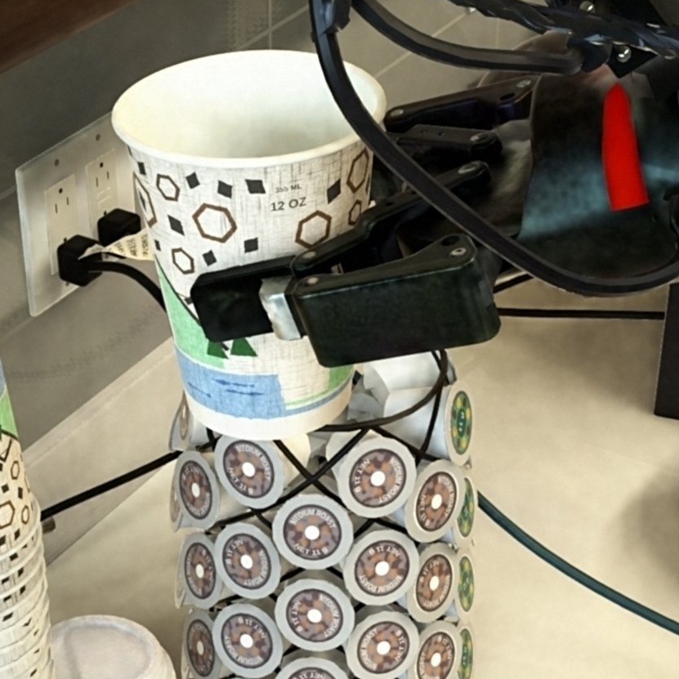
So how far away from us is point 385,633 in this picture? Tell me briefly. Roughly 113.8 cm from the viewpoint.
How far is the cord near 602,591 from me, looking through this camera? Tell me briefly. 124.3 cm or so.
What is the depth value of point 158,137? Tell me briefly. About 63.5 cm.
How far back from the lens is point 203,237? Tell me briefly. Somewhere near 59.3 cm.
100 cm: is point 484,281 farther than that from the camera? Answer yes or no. no
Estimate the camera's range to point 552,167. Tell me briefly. 55.9 cm from the camera.
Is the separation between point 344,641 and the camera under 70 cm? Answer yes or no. no
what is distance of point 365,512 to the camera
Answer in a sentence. I'd estimate 108.2 cm.
